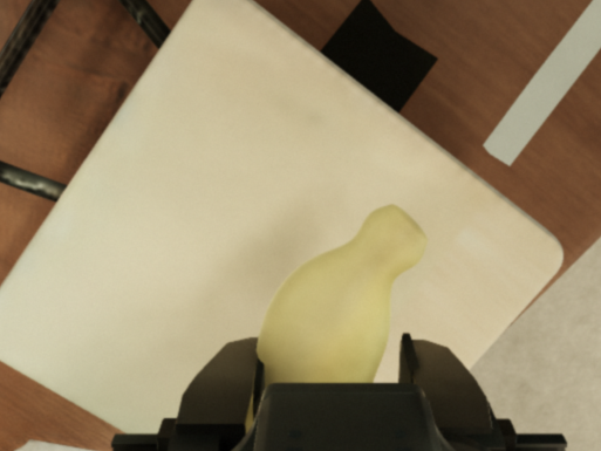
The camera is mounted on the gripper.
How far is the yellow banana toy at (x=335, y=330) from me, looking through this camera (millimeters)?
152 mm

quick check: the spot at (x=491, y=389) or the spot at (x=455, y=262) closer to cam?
the spot at (x=455, y=262)

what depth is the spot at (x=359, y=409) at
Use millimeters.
106 mm

